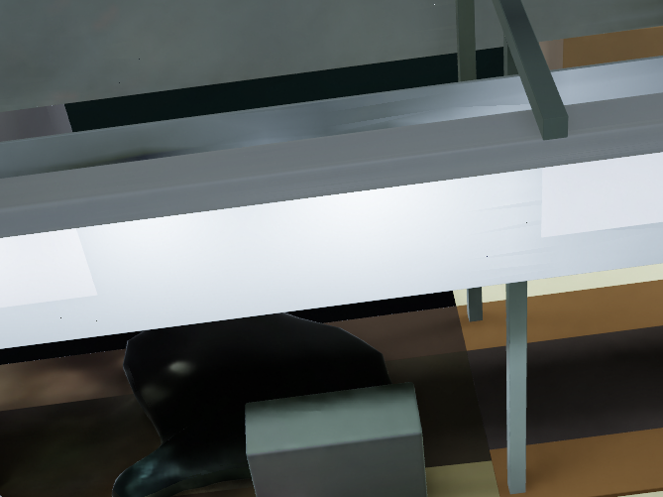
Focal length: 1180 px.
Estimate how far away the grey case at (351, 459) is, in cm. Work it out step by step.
Actual size ≈ 30.8 cm
Opposite edges: (250, 472), (423, 450)
Apparent size = √((423 - 250)² + (472 - 450)²) = 174 px
Depth = focal length · actual size / apparent size = 1180 · 30.8 / 174 = 208.9 cm
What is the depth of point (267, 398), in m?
2.406
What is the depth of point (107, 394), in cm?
255.8
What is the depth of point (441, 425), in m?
2.399
